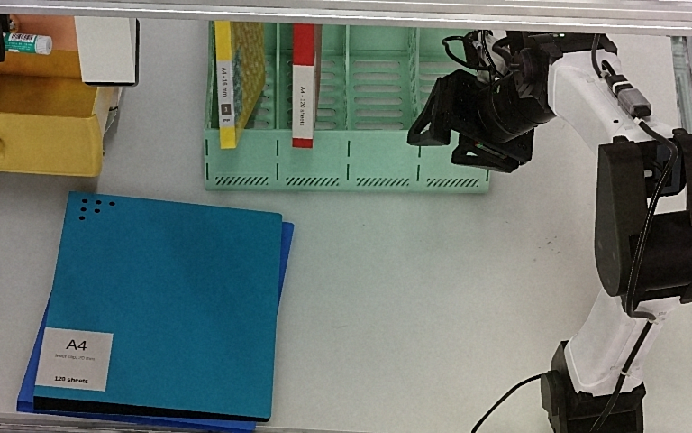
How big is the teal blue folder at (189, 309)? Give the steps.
Physical span ≈ 23.7 cm
Edge pixels: (50, 300), (276, 315)
Apparent span = √((276 - 50)² + (315 - 300)²) = 226 px
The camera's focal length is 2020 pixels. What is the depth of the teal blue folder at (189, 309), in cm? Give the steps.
Depth = focal length × physical span / apparent span = 2020 × 23.7 / 226 = 211.8 cm
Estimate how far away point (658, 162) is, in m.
1.637
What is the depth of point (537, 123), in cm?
192.5
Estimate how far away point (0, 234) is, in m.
2.238
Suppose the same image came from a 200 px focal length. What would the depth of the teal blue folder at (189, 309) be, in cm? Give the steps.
Depth = focal length × physical span / apparent span = 200 × 23.7 / 226 = 21.0 cm
